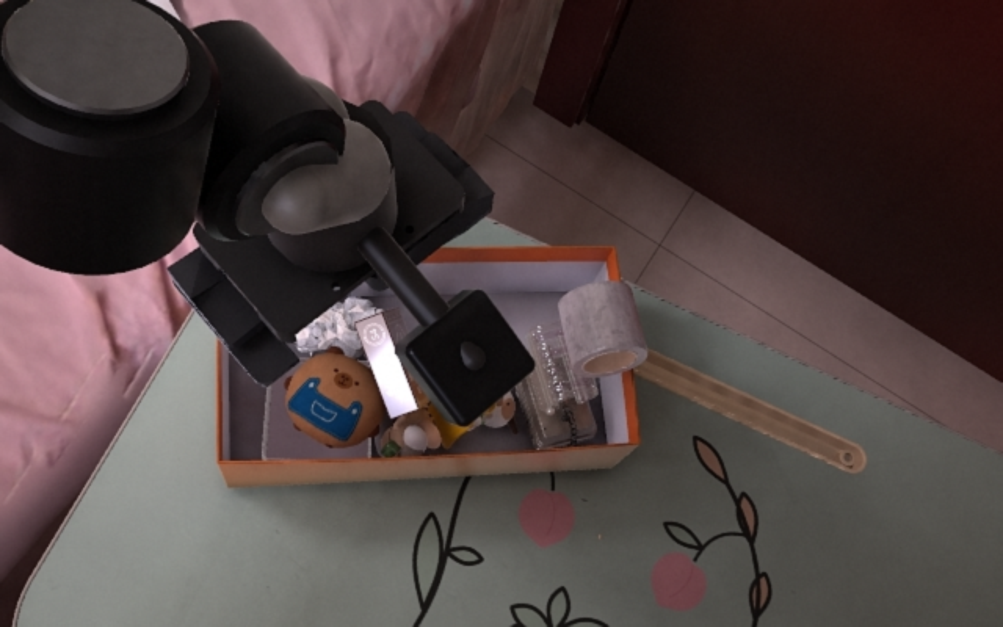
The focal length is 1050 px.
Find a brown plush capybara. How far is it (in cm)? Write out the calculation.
Location: (331, 378)
Edges: (313, 355), (354, 446)
Size in pixels = sqrt((354 - 313)**2 + (446 - 355)**2) = 100 px
Real size ~ 5.9 cm
Depth = focal length * real size / size in pixels = 1050 * 5.9 / 100 = 62.0 cm
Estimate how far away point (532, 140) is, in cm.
140.9
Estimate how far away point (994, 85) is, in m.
1.015
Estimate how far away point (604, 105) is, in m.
1.374
